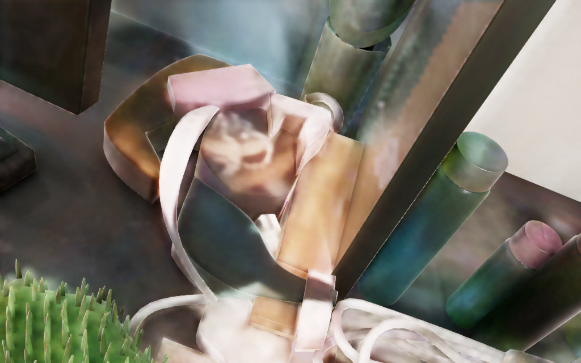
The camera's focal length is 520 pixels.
Q: How far off is the pink-capped bottle at 474,305 from whoever took this picture?
1. 28 inches 2. 14 inches 3. 54 inches
A: 2. 14 inches
Q: How far off is the white power cord at 444,340 from whoever took this picture?
1. 78 inches 2. 12 inches 3. 23 inches 4. 42 inches
A: 2. 12 inches
Q: How far off is the spot at 93,26 from whoever took this picture?
1. 11 inches 2. 5 inches
A: 1. 11 inches
Q: How far off is the spot at 341,359 from whoever took this picture?
1. 22 inches 2. 41 inches 3. 12 inches
A: 3. 12 inches
Q: How far off is the spot at 284,354 from whoever took this picture?
1. 6 inches 2. 12 inches
A: 2. 12 inches
Q: How far off is the spot at 109,316 from whoever took this picture?
1. 6 inches 2. 11 inches 3. 43 inches 4. 22 inches
A: 2. 11 inches
Q: Report the depth value at the spot at 115,359.
1. 6 inches 2. 2 inches 3. 10 inches 4. 4 inches
A: 3. 10 inches
